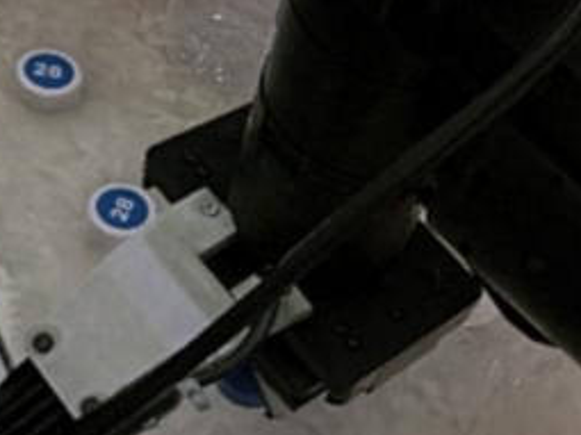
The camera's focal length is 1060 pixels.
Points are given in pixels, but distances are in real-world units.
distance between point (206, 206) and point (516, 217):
4.6 in.
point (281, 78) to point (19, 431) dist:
4.9 in.
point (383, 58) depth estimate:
9.5 in.
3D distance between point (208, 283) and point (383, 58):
3.8 in.
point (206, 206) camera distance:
12.6 in.
